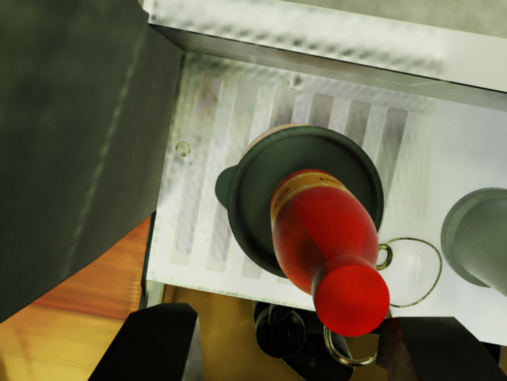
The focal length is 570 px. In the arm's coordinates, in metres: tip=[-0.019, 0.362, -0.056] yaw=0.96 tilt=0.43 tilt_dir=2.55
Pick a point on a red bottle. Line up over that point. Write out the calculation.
Red bottle: at (319, 245)
Going straight down, the gripper lands at: (285, 274)
Gap right in the image ≈ 0.007 m
Gap up in the image ≈ 0.013 m
Image right, in the arm's axes = (cos(yaw), sin(yaw)) = (cos(0.96), sin(0.96)) = (0.574, 0.819)
Image up, in the arm's axes = (-sin(yaw), cos(yaw)) = (-0.819, 0.574)
Move = gap right × image right + gap up × image up = 0.007 × (0.574, 0.819) + 0.013 × (-0.819, 0.574) = (-0.007, 0.013) m
New position = tip + move = (-0.019, 0.362) + (-0.007, 0.013) = (-0.026, 0.375) m
Length of the move = √((-0.007)² + 0.013²) = 0.015 m
Lined up to begin with (within 0.02 m)? 0.015 < 0.02, so yes
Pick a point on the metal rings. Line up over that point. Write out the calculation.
Metal rings: at (387, 260)
Going straight down, the gripper lands at: (285, 274)
Gap right in the image ≈ 0.057 m
Gap up in the image ≈ -0.029 m (as if seen from straight overhead; perspective puts the point's pixel above the landing spot)
Image right, in the arm's axes = (cos(yaw), sin(yaw)) = (cos(0.96), sin(0.96)) = (0.574, 0.819)
Image up, in the arm's axes = (-sin(yaw), cos(yaw)) = (-0.819, 0.574)
Move = gap right × image right + gap up × image up = 0.057 × (0.574, 0.819) + (-0.029) × (-0.819, 0.574) = (0.056, 0.030) m
New position = tip + move = (-0.019, 0.362) + (0.056, 0.030) = (0.037, 0.392) m
Length of the move = √(0.056² + 0.030²) = 0.064 m
Lined up to begin with (within 0.02 m)? 0.064 ≥ 0.02, so no
